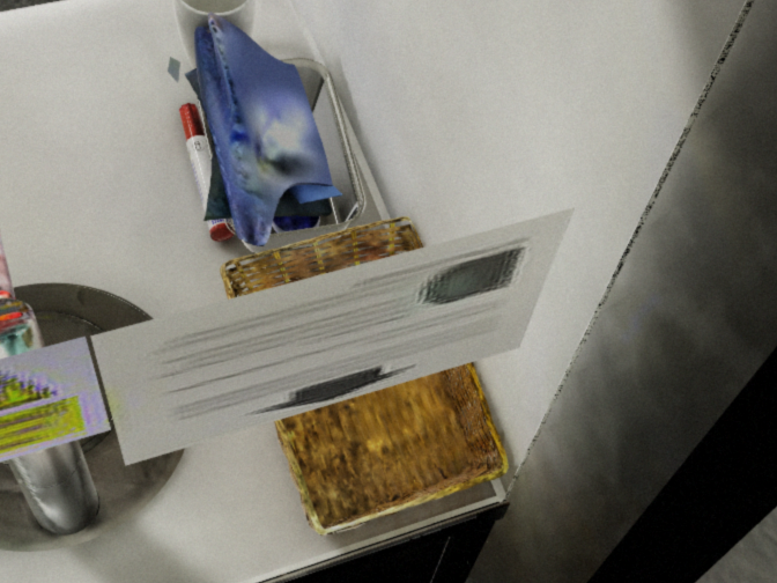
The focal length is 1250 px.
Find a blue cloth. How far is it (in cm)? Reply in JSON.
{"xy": [264, 125], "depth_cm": 103.4}
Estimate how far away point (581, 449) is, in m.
0.798
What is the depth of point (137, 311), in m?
1.002
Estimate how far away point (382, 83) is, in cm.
99.2
